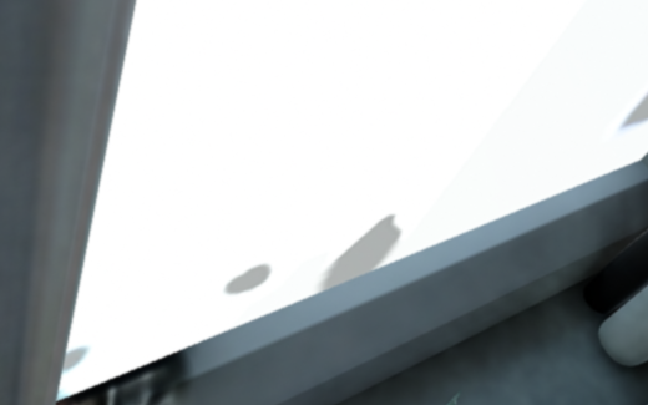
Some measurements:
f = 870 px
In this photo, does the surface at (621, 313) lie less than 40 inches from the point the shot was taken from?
Yes.

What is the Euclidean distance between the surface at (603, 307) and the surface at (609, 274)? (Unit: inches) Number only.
1.1

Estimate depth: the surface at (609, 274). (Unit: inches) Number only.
22.4

